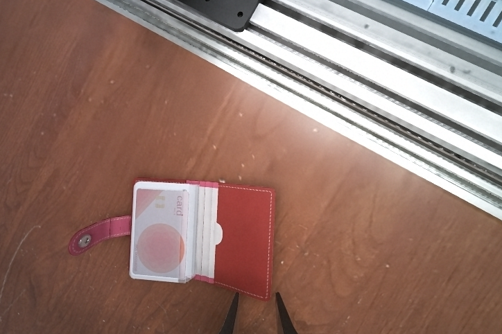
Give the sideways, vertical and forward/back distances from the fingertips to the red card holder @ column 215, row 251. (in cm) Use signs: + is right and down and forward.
-4.2, -1.2, +4.5
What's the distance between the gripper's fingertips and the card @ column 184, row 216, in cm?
9.5
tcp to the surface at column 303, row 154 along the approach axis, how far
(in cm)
3.8
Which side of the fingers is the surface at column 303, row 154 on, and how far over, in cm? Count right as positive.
+4.6
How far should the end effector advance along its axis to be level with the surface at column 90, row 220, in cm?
7.0
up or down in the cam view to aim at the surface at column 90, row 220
up
